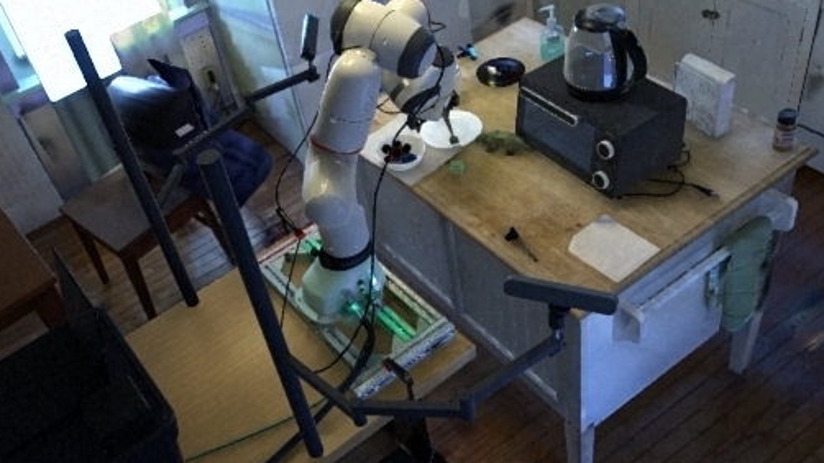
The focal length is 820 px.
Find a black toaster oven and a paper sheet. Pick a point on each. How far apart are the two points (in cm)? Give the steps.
Black toaster oven: at (601, 140), depth ≈ 193.0 cm
Paper sheet: at (627, 247), depth ≈ 188.1 cm
Offset in the image plane ≈ 25.4 cm
Depth offset = 193.0 - 188.1 = 4.9 cm
Distance = sqrt(offset in the image plane^2 + depth offset^2) = sqrt(25.4^2 + 4.9^2) = 25.9 cm
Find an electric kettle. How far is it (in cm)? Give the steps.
Location: (598, 28)
Edge pixels: (606, 4), (606, 101)
Size in the image = 101 - 4 = 97 px
Real size ≈ 22.7 cm
Depth = focal length * real size / size in the image = 820 * 22.7 / 97 = 191.9 cm
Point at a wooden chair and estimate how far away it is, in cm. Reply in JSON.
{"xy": [110, 212], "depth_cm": 313.4}
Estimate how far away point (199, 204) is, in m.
3.166
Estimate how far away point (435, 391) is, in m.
2.777
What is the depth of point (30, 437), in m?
1.575
